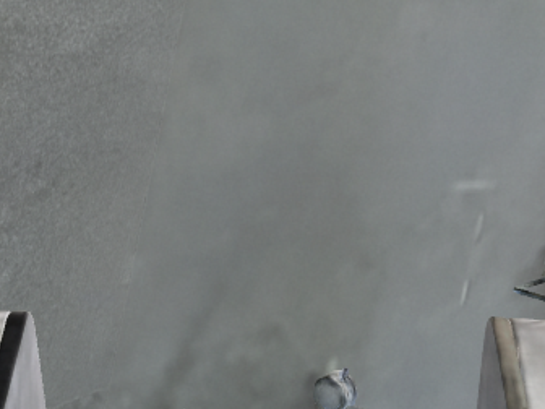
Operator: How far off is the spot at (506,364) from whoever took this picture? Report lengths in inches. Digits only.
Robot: 4.6
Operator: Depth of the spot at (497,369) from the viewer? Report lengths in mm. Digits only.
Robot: 118
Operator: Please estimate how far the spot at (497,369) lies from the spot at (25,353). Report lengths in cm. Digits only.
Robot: 3.9
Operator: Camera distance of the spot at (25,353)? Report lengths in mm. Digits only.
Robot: 122
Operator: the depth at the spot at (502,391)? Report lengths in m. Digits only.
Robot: 0.115
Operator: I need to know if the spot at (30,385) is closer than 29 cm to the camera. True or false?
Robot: True.
